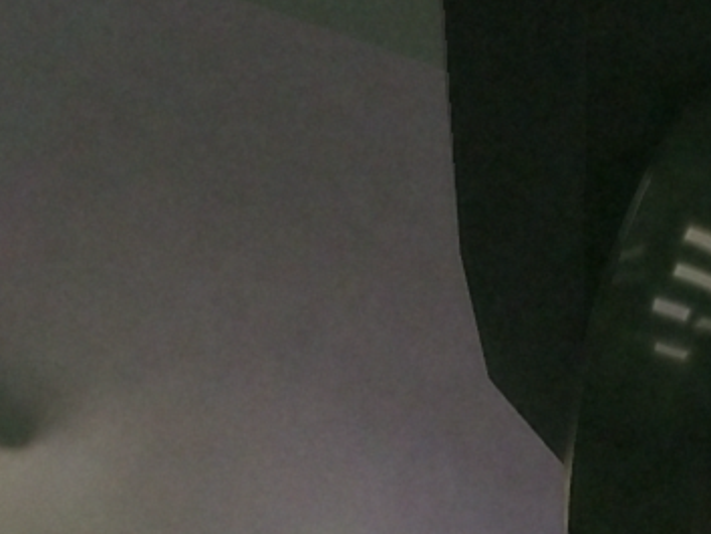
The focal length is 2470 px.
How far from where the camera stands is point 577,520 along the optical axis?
0.191 metres

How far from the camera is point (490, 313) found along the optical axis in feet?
0.814

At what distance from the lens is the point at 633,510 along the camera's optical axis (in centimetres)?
18.6

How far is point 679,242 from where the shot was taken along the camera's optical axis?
7.09 inches

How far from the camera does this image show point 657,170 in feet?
0.609

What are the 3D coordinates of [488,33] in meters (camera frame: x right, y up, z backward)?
(0.011, 0.020, -0.213)

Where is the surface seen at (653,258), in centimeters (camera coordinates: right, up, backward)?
(2.2, 0.1, -18.0)

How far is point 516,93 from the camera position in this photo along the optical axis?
0.214 m

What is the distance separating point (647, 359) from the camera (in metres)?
0.179

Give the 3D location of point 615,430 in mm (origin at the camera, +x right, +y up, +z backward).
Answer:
(19, -12, -182)

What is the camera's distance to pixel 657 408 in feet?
0.590

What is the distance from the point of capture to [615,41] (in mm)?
195
